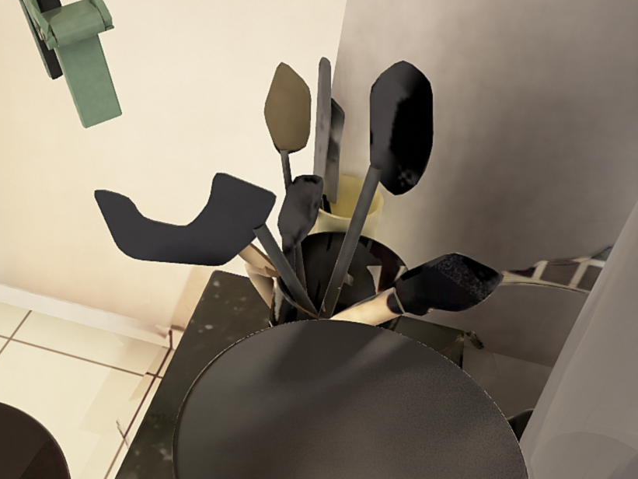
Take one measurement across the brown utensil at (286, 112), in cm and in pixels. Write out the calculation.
True size ≈ 8.8 cm
Edges: (285, 185), (288, 65)
Size in pixels = √((288 − 285)² + (185 − 65)²) = 120 px
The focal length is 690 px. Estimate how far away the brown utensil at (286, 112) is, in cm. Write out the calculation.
Depth = focal length × true size / size in pixels = 690 × 8.8 / 120 = 50.6 cm
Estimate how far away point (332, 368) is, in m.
0.365
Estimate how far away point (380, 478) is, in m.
0.319
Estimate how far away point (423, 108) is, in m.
0.425
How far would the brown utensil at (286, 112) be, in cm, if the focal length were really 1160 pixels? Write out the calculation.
Depth = focal length × true size / size in pixels = 1160 × 8.8 / 120 = 85.1 cm
